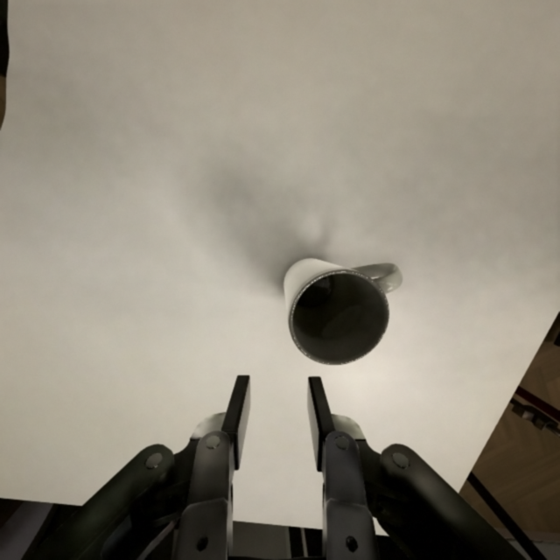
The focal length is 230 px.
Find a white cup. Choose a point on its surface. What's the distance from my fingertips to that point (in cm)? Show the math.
Where the fingertips would meet: at (278, 389), depth: about 13.0 cm
White cup: at (340, 328), depth: about 24.0 cm
Ahead = object depth - fingertip depth = 24.0 - 13.0 = 11.0 cm
Right of the fingertips: about 6.5 cm
Down from the fingertips: about -1.1 cm
Distance = sqrt(ahead^2 + right^2 + down^2) = sqrt(11.0^2 + 6.5^2 + (-1.1)^2) = 12.8 cm
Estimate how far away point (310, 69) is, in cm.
25.5
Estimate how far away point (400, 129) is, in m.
0.277
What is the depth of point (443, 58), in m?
0.263
